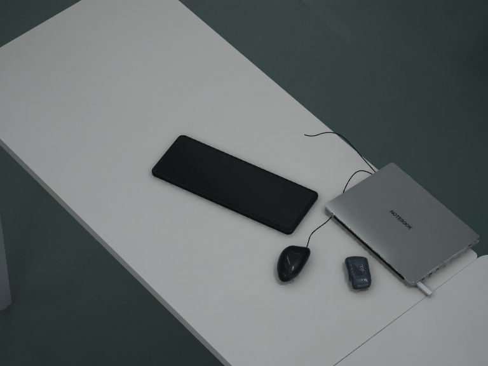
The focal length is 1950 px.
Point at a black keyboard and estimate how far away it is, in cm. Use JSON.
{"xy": [184, 161], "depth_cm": 436.6}
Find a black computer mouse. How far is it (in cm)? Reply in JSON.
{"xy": [290, 266], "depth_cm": 413.8}
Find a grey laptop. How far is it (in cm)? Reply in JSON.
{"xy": [403, 244], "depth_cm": 420.1}
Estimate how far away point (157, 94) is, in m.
4.520
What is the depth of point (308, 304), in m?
4.115
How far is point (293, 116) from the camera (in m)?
4.477
